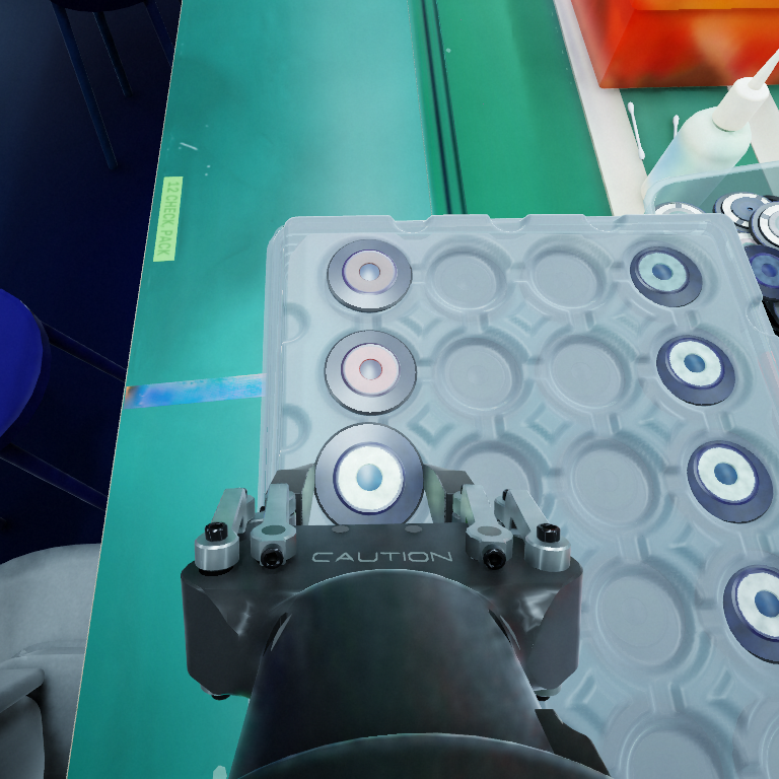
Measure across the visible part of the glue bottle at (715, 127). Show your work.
Physical span ≈ 4.9 cm
Endpoints: (702, 110), (740, 158)
Apparent span = sqrt((740 - 702)^2 + (158 - 110)^2) = 61 px
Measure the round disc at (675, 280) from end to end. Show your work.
Physical span ≈ 4.3 cm
Endpoints: (632, 259), (699, 293)
Apparent span = sqrt((699 - 632)^2 + (293 - 259)^2) = 75 px
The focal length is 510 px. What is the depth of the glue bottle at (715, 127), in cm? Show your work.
Depth = focal length * physical span / apparent span = 510 * 4.9 / 61 = 41.0 cm
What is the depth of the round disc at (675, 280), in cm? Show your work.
Depth = focal length * physical span / apparent span = 510 * 4.3 / 75 = 29.2 cm
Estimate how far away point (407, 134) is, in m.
0.514
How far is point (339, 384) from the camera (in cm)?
27.3
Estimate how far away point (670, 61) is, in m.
0.508
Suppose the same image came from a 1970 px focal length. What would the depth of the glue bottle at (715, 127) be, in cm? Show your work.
Depth = focal length * physical span / apparent span = 1970 * 4.9 / 61 = 158.2 cm
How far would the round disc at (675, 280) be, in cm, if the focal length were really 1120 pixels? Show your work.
Depth = focal length * physical span / apparent span = 1120 * 4.3 / 75 = 64.2 cm
